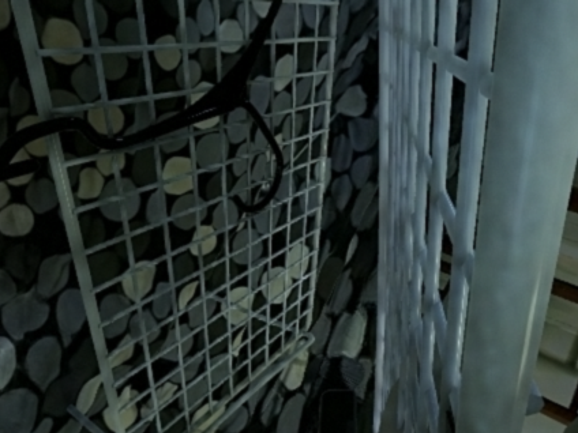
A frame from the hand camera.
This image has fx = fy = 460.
Which one, up or down in the camera frame, makes the tool point straight at the black coat hanger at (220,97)? Up
Please estimate how far the white wire rack at (113,401) lies ahead of the gripper tips along its pointing axis. 18.2 cm
Would the black coat hanger remain out ahead of the end effector after it moves 20 cm forward? Answer yes or no. Yes
Check whether the black coat hanger lies right of the TCP. Answer yes or no. No
Give the lateral move that would center the gripper on the white wire rack at (113,401). Left by 17.7 cm
